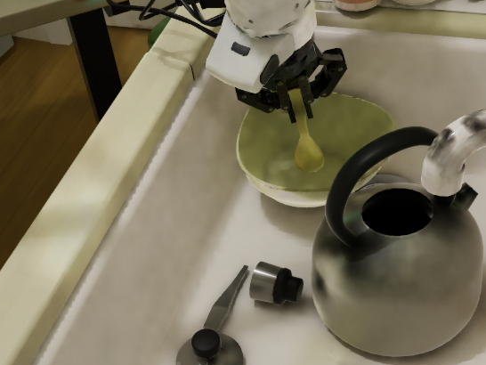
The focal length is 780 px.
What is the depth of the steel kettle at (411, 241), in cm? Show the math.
Real size ≈ 17.0 cm
Endpoints: (313, 241), (482, 241)
Apparent size = 482 − 313 = 169 px
Depth = focal length × real size ÷ apparent size = 780 × 17.0 ÷ 169 = 78.5 cm
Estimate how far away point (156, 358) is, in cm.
84.3
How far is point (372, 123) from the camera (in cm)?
100.2
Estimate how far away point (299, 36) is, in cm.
78.9
